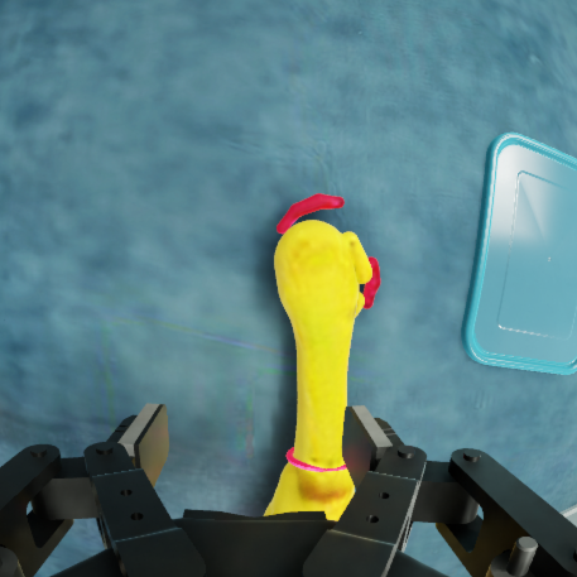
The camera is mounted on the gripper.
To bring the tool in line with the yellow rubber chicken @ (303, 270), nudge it right.
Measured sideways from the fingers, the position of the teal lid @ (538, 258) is 17.2 cm to the right.
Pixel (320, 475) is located 6.5 cm from the end effector's fingertips.
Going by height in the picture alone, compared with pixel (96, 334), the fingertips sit lower.
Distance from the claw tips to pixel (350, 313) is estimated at 7.4 cm.
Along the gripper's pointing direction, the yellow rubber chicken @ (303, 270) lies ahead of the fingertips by 4.0 cm.
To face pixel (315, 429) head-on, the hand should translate 2.9 cm to the right and 2.0 cm down.
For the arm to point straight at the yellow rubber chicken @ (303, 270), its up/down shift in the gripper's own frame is 5.8 cm up.
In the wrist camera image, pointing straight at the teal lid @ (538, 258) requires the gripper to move up.
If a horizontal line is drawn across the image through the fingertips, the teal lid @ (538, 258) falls above it.
